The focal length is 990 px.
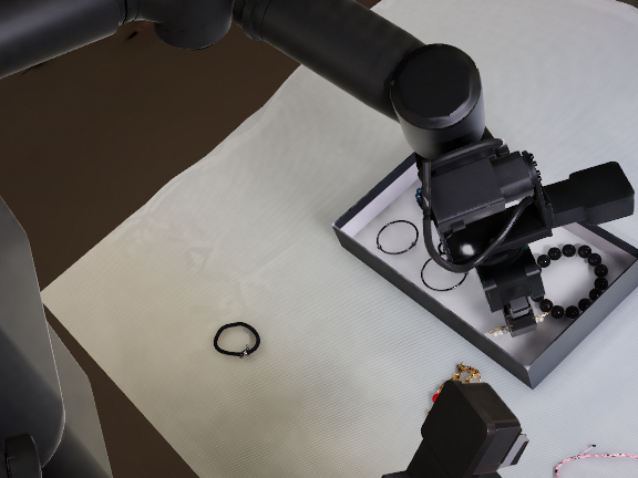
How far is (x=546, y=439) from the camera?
969mm

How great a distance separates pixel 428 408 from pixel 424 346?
7.6 centimetres

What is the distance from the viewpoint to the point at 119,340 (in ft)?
3.987

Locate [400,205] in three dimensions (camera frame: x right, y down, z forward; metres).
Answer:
(0.099, -0.041, 1.207)

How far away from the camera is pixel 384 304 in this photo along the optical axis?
1.127m

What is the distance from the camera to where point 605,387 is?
984mm

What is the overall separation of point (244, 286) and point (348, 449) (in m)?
0.271

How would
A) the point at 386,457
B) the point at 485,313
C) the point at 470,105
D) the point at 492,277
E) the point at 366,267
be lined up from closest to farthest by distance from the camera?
the point at 470,105
the point at 492,277
the point at 386,457
the point at 485,313
the point at 366,267

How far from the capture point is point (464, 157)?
856mm

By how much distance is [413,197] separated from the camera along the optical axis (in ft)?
3.965

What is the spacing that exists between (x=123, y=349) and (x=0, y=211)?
0.487 m

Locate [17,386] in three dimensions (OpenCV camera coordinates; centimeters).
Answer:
(-19.0, 9.3, 61.9)

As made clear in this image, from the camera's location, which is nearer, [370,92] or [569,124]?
[370,92]

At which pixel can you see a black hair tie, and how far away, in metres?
(244, 324), 1.155 metres

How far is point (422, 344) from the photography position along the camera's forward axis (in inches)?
42.47

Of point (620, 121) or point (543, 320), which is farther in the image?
point (620, 121)

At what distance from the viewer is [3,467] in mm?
495

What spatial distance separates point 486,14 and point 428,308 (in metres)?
0.493
